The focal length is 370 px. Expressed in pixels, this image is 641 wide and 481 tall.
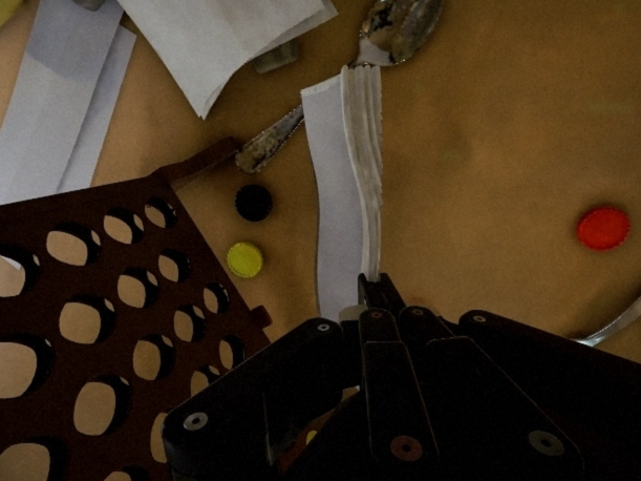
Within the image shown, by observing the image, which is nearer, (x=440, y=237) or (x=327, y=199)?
(x=327, y=199)

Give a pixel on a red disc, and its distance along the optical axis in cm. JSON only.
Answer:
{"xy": [596, 225], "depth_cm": 26.4}

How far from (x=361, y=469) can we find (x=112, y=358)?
0.489 ft

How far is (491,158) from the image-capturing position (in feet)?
0.885

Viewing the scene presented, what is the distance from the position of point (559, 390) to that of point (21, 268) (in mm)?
472

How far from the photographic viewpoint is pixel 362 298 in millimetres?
155

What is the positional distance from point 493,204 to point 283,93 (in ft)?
0.591

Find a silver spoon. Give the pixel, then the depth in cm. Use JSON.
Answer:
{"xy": [394, 14], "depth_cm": 25.1}

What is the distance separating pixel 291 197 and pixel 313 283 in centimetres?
7.7

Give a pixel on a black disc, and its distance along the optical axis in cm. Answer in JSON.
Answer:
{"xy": [250, 199], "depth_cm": 31.0}

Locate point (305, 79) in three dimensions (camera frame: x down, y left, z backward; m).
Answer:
(-0.121, 0.011, -0.279)

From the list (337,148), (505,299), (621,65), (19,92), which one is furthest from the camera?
(19,92)

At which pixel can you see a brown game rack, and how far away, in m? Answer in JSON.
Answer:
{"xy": [70, 473], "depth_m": 0.140}

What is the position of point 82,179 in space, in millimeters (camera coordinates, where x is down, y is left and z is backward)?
(-56, 218, -340)

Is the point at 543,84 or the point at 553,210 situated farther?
the point at 553,210

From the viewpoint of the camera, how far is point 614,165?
256 mm

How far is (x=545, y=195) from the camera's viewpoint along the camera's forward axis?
27.0 centimetres

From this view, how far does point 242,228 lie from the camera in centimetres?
32.4

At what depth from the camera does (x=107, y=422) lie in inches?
16.85

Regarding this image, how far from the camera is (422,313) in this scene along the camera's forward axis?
0.401 ft

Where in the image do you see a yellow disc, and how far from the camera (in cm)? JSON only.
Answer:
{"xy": [243, 265], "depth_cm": 32.9}

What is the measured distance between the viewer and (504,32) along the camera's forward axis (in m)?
0.246
